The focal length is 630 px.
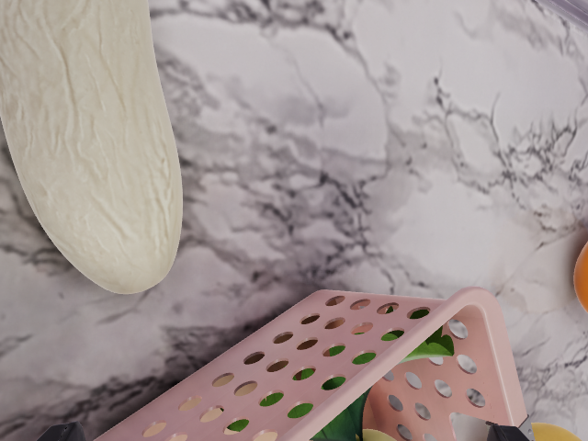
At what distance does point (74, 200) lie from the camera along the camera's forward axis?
18.2 centimetres

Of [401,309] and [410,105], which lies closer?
[401,309]

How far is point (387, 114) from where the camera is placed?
308 millimetres

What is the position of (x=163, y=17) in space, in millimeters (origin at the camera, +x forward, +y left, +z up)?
(233, 48, 75)

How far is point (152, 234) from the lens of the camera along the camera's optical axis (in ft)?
0.64

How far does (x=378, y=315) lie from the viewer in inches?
9.28

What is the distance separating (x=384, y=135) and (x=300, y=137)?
53 mm

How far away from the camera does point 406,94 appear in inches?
12.44

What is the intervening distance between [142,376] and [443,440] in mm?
135

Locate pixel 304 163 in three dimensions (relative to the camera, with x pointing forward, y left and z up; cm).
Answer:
(27.9, -0.5, 2.5)

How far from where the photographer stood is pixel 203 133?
0.25 meters

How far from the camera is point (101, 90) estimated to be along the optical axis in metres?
0.18

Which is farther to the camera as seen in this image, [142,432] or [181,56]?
[181,56]

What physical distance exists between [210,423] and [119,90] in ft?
0.36

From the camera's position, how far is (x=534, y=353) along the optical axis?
1.335 ft

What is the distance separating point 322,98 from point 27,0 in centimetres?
14.1

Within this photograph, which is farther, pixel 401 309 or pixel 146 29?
pixel 401 309
